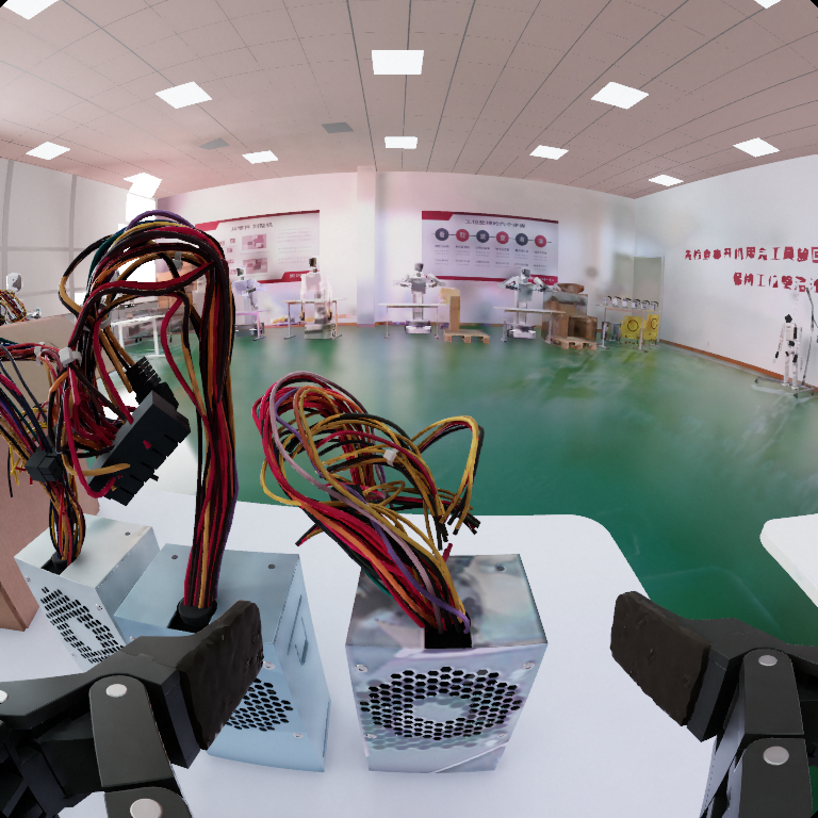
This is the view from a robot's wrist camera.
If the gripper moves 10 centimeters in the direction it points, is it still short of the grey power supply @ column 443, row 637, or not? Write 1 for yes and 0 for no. 0
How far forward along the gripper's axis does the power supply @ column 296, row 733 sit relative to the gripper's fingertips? 6.5 centimeters
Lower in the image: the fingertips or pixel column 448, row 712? pixel column 448, row 712
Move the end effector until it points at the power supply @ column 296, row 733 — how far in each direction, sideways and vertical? left: 7.0 centimeters, down: 11.0 centimeters
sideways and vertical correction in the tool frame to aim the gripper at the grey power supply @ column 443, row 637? right: 0.6 centimeters, down: 3.1 centimeters
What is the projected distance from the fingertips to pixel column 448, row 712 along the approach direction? 5.7 centimeters
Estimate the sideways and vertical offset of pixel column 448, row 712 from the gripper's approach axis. right: 1.1 centimeters, down: 8.2 centimeters
